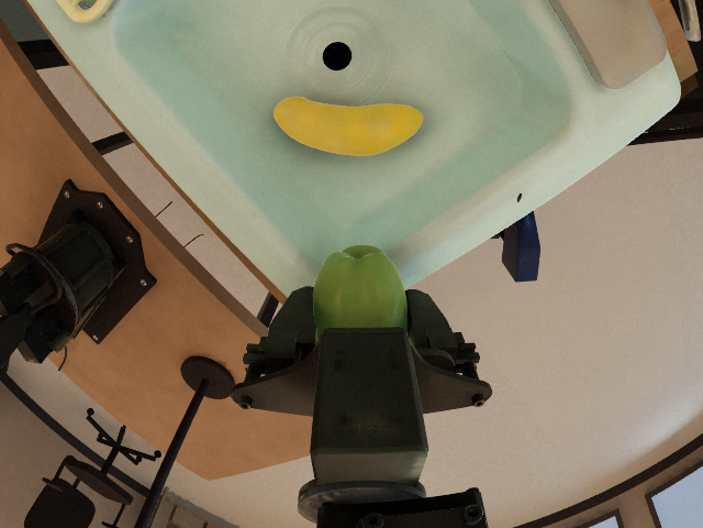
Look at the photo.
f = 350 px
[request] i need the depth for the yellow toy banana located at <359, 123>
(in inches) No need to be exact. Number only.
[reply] 7
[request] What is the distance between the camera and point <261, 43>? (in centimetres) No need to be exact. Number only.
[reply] 18
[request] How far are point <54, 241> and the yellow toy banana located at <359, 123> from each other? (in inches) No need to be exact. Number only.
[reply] 12
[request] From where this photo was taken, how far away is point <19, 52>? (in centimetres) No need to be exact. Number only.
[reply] 23
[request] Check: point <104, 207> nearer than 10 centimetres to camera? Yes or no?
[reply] no
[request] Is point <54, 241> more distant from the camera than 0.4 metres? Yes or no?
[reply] no
